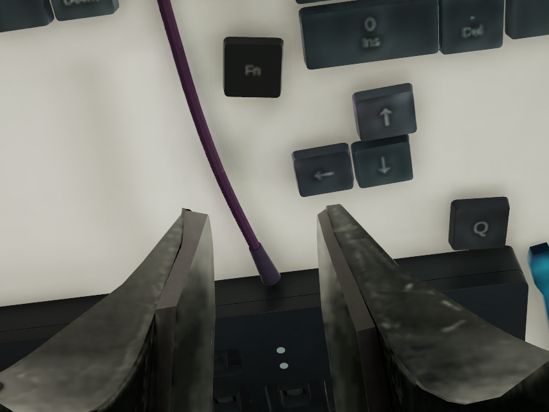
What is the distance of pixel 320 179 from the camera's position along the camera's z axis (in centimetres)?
22.4

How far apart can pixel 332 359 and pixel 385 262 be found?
0.03 meters

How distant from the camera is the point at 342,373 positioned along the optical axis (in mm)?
118

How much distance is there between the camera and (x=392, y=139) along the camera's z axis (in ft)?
0.72

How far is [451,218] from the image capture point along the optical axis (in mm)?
235

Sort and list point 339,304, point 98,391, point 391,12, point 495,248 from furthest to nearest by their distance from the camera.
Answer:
point 495,248 → point 391,12 → point 339,304 → point 98,391

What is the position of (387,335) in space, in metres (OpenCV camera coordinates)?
(0.012, 0.014, 0.086)

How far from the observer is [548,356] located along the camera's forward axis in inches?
2.95

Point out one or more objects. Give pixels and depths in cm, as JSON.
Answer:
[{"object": "black keycap", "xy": [262, 55], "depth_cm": 20.3}, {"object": "purple keyboard cord", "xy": [197, 116], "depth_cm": 21.4}, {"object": "arrow keycap", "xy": [335, 175], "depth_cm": 22.3}, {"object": "number pad keycap", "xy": [352, 22], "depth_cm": 19.8}]

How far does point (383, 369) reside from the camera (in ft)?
0.29

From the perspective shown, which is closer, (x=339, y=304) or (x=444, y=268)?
(x=339, y=304)

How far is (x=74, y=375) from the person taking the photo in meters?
0.08

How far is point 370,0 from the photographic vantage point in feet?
0.65

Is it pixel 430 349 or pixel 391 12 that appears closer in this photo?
pixel 430 349

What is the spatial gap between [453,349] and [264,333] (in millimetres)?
167

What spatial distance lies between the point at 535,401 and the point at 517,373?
3.2 cm

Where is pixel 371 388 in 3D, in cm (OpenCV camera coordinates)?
(1.1, 2.0, 8.7)

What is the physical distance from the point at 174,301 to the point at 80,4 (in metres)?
0.12
